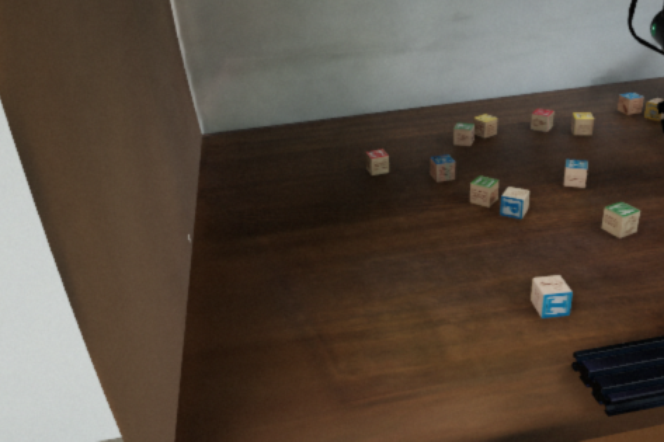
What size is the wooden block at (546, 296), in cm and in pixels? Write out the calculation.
True size: about 4.3 cm
Opposite edges: (530, 298), (572, 294)
Apparent size = sqrt((572 - 530)^2 + (298 - 294)^2) = 42 px
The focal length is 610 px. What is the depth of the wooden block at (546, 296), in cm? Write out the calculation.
Distance from the camera = focal length * true size / apparent size = 610 * 4.3 / 42 = 62.5 cm
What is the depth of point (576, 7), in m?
1.183
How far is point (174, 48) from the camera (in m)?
1.002
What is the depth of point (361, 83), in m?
1.175
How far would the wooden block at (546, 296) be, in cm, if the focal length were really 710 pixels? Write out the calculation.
Distance from the camera = focal length * true size / apparent size = 710 * 4.3 / 42 = 72.7 cm
